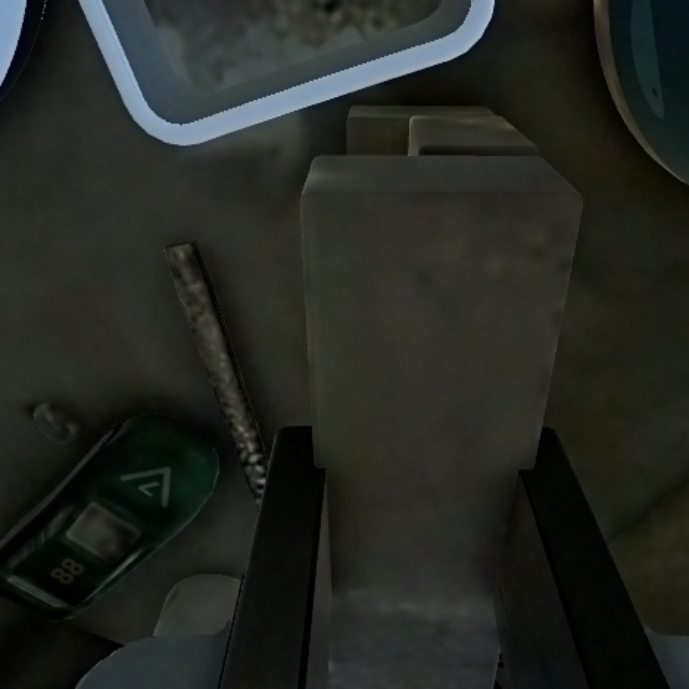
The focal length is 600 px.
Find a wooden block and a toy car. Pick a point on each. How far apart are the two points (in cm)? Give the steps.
Wooden block: pixel (401, 460), depth ≈ 6.5 cm
Toy car: pixel (75, 552), depth ≈ 13.8 cm
Difference across the image ≈ 7.9 cm
Depth difference = 13.8 - 6.5 = 7.3 cm
Straight-line distance = √(difference across the image² + depth difference²) = √(7.9² + 7.3²) = 10.8 cm
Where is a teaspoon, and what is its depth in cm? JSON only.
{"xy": [192, 289], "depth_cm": 12.1}
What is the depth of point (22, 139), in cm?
11.0
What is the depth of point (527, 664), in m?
0.060
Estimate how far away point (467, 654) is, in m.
0.082
